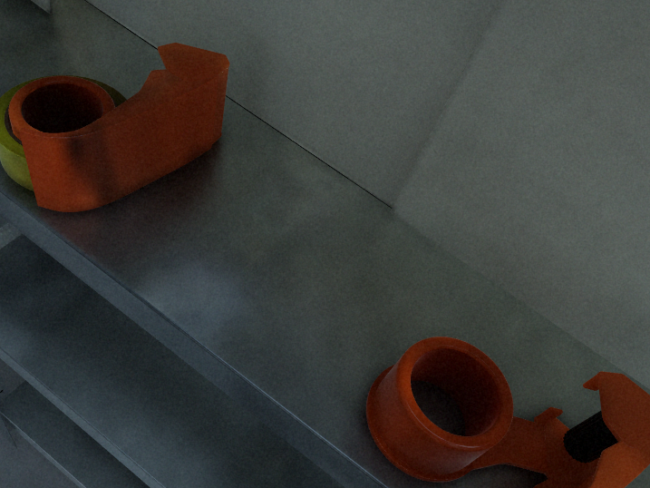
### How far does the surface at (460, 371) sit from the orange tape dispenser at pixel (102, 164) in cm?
27.2 centimeters

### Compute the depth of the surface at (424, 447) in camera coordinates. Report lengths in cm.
33.9 centimeters

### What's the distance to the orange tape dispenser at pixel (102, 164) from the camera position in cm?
39.4 centimeters

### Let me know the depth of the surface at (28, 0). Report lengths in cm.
54.8 centimeters

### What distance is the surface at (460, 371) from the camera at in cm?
38.3 centimeters

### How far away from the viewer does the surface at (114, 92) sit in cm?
44.4 centimeters

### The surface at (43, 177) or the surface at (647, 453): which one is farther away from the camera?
the surface at (43, 177)

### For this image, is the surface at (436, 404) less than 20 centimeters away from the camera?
no

